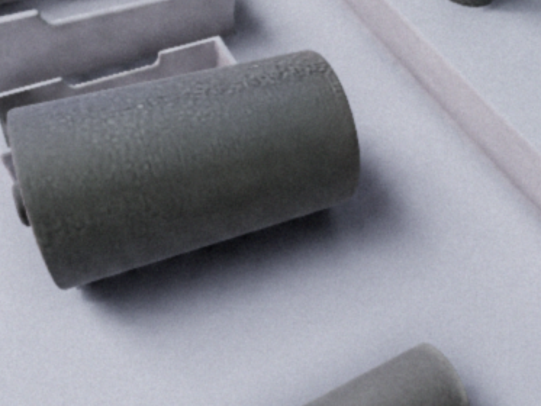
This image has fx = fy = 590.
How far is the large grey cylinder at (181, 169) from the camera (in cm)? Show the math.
Actual size ≈ 5.8 cm
Opposite edges: (14, 204), (356, 134)
Apparent size = √((356 - 14)² + (204 - 134)²) = 349 px
Distance = focal length · actual size / apparent size = 590 · 5.8 / 349 = 9.8 cm
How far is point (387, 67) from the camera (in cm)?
16.6
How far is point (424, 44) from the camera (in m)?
0.154
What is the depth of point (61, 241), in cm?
9.3
